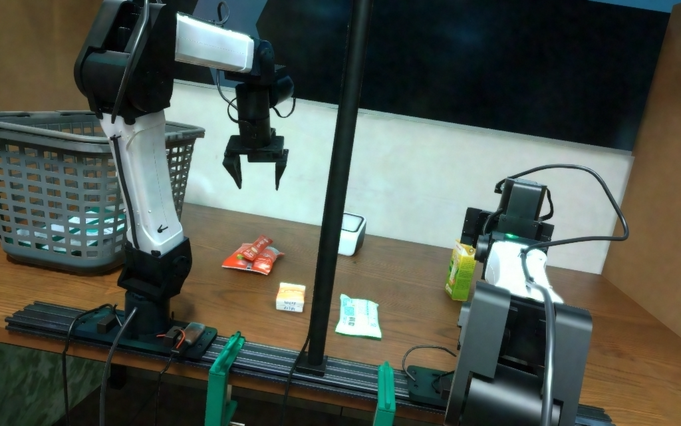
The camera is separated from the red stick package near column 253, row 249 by 98 centimeters.
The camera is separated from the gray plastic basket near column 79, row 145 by 70 centimeters.
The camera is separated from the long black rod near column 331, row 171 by 54 centimeters.
